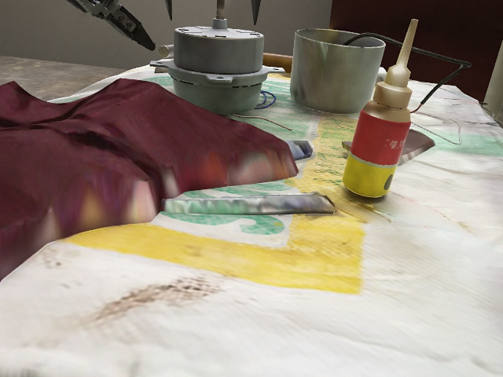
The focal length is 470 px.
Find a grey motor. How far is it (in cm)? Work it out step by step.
Position in the image: (215, 56)
Edge pixels: (173, 45), (263, 45)
Size in the image = 263 - 173 = 90 px
Physical size ≈ 9.9 cm
Distance = focal length × physical size / size in the image = 470 × 9.9 / 90 = 51.7 cm
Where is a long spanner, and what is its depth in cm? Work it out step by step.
Position in the image: (317, 200)
Edge pixels: (161, 204), (333, 202)
Size in the image = √((333 - 161)² + (204 - 202)²) = 172 px
Physical size ≈ 11.9 cm
Distance = focal length × physical size / size in the image = 470 × 11.9 / 172 = 32.5 cm
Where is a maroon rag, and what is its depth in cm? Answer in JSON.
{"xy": [126, 177], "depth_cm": 28.7}
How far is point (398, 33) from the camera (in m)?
1.341
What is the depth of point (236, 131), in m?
0.386
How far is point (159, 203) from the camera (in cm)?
30.4
